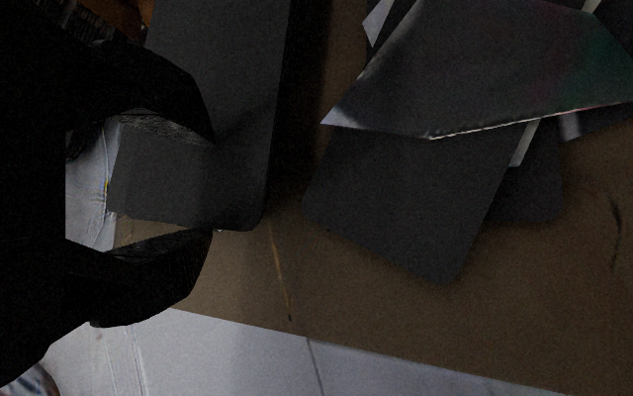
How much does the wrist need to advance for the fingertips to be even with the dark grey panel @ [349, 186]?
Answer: ~0.027 meters
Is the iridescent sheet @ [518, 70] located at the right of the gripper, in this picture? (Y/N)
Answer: Y
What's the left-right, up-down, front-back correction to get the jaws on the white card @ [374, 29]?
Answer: Right by 0.109 meters, up by 0.119 meters, forward by 0.049 meters
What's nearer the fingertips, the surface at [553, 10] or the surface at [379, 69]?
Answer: The surface at [379, 69]
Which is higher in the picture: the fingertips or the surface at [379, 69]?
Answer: The surface at [379, 69]
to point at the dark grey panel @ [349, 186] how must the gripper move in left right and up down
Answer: Right by 0.091 meters, up by 0.000 meters
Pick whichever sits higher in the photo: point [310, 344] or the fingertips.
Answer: The fingertips
